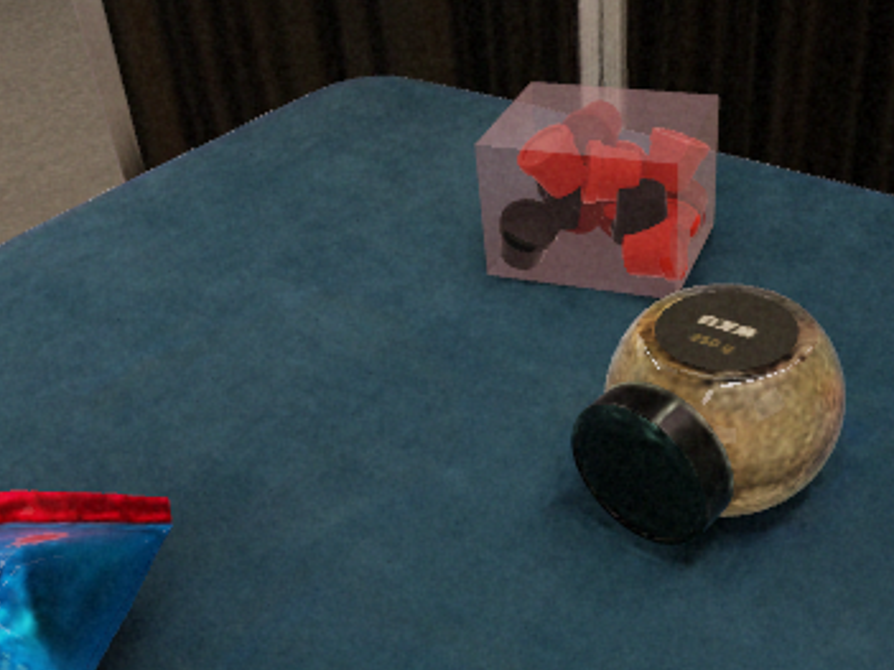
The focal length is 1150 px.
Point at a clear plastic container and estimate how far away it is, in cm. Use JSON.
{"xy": [645, 161], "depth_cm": 56.8}
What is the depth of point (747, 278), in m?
0.621
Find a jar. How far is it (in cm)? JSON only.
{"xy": [762, 342], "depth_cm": 45.3}
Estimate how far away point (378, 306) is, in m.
0.633
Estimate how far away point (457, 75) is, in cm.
114.3
